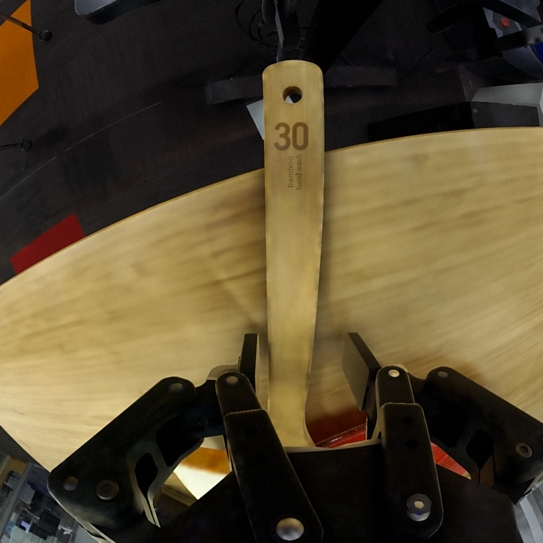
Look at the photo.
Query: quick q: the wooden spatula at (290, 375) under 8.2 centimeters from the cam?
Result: no
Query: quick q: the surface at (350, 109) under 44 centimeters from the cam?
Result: no
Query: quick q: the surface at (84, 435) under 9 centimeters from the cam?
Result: no
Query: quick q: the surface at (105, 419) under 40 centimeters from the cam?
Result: yes
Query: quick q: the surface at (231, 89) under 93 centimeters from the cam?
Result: yes
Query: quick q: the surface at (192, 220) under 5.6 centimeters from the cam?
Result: no
